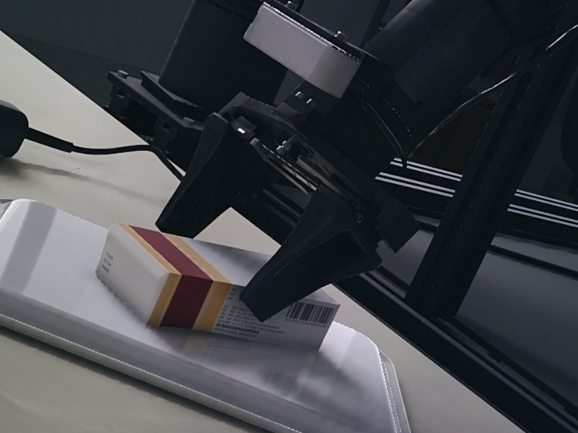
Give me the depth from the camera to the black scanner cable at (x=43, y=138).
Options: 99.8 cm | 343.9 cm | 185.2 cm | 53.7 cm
99.8 cm
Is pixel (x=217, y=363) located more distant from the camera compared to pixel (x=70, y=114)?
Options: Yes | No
No
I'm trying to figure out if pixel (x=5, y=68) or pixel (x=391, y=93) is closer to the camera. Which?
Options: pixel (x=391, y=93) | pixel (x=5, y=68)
pixel (x=391, y=93)
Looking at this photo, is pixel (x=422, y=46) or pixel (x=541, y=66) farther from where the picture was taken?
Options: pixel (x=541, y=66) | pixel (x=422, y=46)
pixel (x=541, y=66)
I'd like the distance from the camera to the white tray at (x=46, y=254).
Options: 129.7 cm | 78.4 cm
78.4 cm
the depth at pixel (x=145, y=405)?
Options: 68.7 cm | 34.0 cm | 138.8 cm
68.7 cm
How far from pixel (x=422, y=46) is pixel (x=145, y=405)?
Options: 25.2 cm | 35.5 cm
25.2 cm
